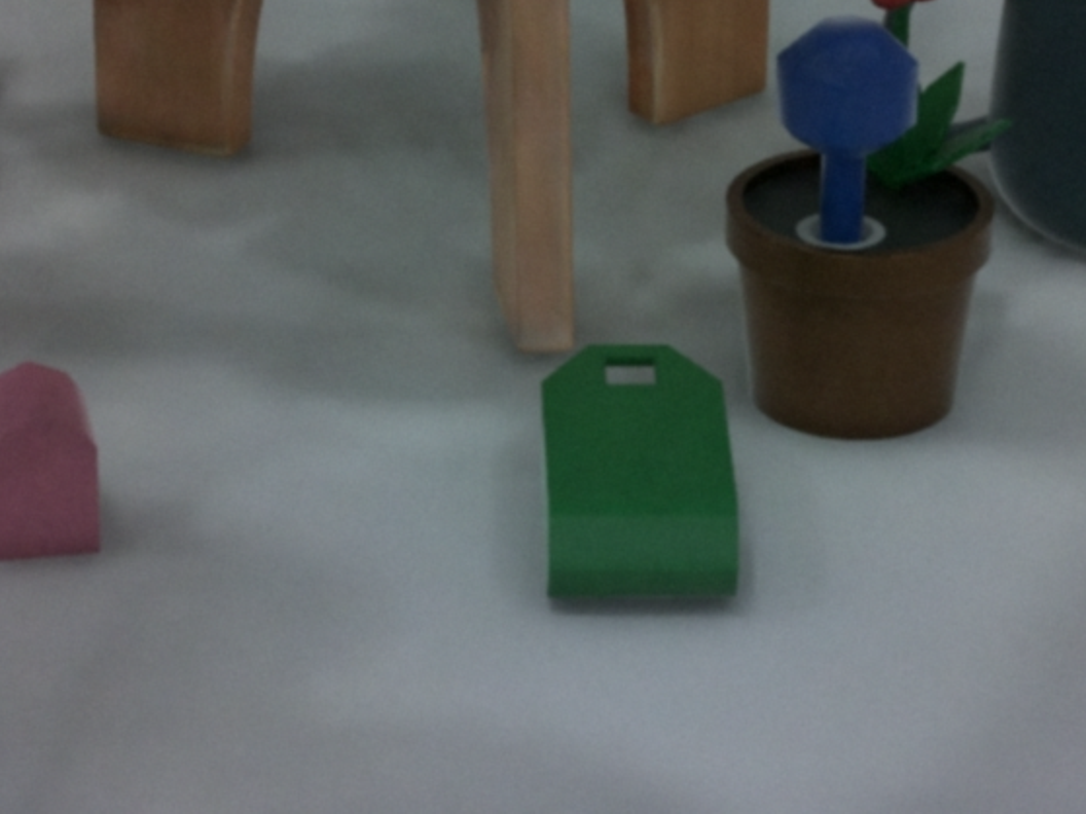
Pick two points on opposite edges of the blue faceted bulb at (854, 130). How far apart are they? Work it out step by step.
Real span ≈ 3.0 cm
Edges: (786, 130), (908, 130)
Span in the image = 908 - 786 = 122 px
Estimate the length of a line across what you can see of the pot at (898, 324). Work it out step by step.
Real span ≈ 6.5 cm
Edges: (724, 223), (984, 263)
Span in the image = √((984 - 724)² + (263 - 223)²) = 263 px
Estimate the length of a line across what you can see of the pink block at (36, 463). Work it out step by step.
Real span ≈ 4.6 cm
Edges: (30, 362), (43, 556)
Span in the image = √((43 - 30)² + (556 - 362)²) = 194 px
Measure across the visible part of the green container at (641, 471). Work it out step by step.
Real span ≈ 4.5 cm
Edges: (541, 471), (733, 471)
Span in the image = 733 - 541 = 192 px
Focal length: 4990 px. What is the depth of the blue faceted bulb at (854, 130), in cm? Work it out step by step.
Depth = focal length · real span / span in the image = 4990 · 3.0 / 122 = 122.7 cm
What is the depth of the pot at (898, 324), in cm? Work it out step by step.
Depth = focal length · real span / span in the image = 4990 · 6.5 / 263 = 123.3 cm
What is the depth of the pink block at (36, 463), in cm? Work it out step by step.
Depth = focal length · real span / span in the image = 4990 · 4.6 / 194 = 118.3 cm
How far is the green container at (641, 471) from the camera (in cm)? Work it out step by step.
Depth = focal length · real span / span in the image = 4990 · 4.5 / 192 = 117.0 cm
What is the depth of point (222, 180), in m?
1.376
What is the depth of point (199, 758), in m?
1.097
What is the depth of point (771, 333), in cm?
123.4
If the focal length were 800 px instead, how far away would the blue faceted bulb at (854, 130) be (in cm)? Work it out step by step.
Depth = focal length · real span / span in the image = 800 · 3.0 / 122 = 19.7 cm
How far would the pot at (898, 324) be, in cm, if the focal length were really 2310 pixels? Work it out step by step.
Depth = focal length · real span / span in the image = 2310 · 6.5 / 263 = 57.1 cm
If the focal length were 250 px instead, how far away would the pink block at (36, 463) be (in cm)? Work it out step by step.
Depth = focal length · real span / span in the image = 250 · 4.6 / 194 = 5.9 cm
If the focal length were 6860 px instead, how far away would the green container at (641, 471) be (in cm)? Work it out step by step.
Depth = focal length · real span / span in the image = 6860 · 4.5 / 192 = 160.8 cm
